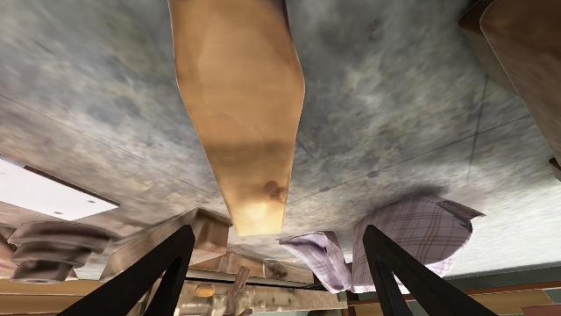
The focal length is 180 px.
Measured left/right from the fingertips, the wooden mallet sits 20 mm left.
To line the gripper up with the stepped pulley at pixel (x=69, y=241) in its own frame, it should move 343 mm left and 180 mm down.
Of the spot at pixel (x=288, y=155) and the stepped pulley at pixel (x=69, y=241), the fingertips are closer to the spot at pixel (x=288, y=155).
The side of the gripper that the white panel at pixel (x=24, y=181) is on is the left.
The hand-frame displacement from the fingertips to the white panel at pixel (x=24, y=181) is 288 mm left, 38 mm down and 95 mm forward.
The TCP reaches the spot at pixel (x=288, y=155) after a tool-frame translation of 6 mm right, 35 mm up and 28 mm forward.
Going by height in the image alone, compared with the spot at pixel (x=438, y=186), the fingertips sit lower.
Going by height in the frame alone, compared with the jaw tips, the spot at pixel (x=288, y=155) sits higher.
